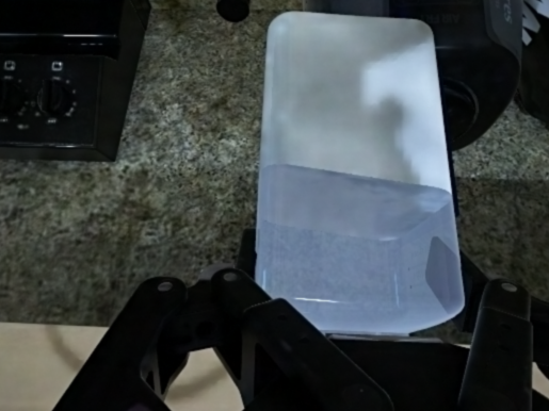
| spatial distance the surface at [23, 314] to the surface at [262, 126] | 558 mm |
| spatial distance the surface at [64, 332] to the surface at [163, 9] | 666 mm |
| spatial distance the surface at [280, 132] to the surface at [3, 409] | 259 mm |
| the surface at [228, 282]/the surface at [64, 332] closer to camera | The surface at [228, 282] |
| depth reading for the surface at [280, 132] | 143 mm |
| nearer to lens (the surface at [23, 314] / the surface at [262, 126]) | The surface at [262, 126] |
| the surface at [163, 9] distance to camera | 730 mm |
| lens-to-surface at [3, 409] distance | 250 mm |
